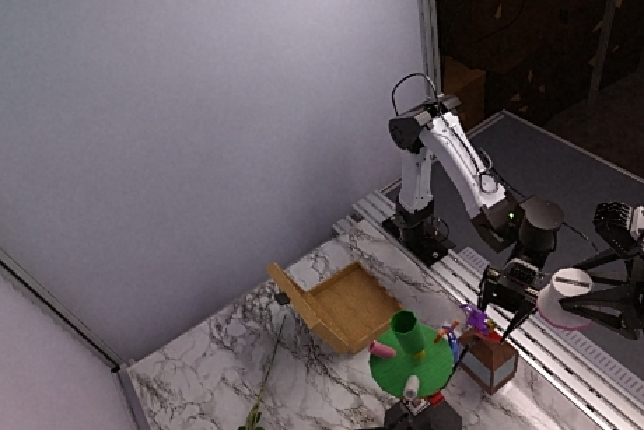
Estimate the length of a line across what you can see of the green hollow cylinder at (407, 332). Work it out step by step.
Real size ≈ 3.6 cm
Endpoints: (396, 338), (420, 326)
Size in pixels = √((420 - 396)² + (338 - 326)²) = 27 px
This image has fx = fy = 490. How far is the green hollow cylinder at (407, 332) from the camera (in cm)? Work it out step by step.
Depth = focal length · real size / size in pixels = 490 · 3.6 / 27 = 65.3 cm
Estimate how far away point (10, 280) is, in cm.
94.1
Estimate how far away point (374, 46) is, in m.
1.137
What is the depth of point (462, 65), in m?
2.189
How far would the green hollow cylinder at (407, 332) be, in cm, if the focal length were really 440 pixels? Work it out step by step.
Depth = focal length · real size / size in pixels = 440 · 3.6 / 27 = 58.7 cm
